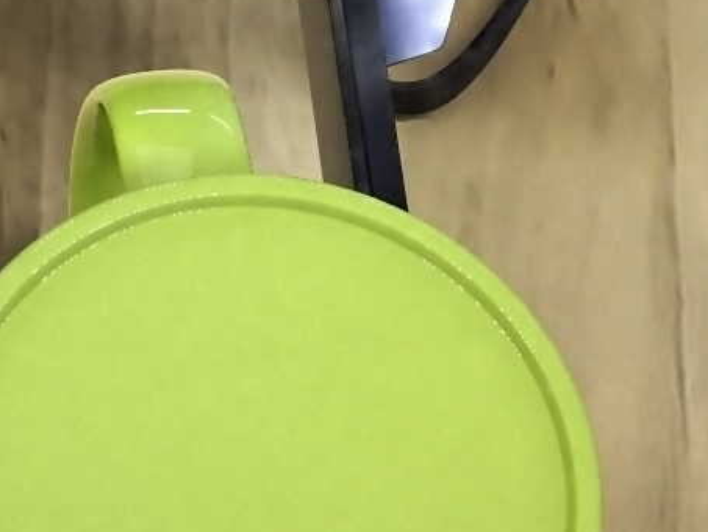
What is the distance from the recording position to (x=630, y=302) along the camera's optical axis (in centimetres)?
53.0

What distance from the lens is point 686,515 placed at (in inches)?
20.26

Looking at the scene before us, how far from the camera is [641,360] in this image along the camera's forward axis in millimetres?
525

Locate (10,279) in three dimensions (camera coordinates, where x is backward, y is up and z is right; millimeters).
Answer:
(-409, -2, -42)

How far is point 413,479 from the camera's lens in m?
0.407

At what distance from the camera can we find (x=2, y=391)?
404mm

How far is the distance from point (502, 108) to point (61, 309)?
14.8 centimetres

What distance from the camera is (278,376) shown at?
0.410 metres

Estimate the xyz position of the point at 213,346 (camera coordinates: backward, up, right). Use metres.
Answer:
(-0.411, -0.010, -0.017)

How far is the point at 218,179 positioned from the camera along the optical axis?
0.420 m

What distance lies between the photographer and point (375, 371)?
1.353ft

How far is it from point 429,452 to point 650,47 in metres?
0.160

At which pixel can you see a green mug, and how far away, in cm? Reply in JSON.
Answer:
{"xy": [182, 509], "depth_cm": 40.1}

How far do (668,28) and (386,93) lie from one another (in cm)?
10.5
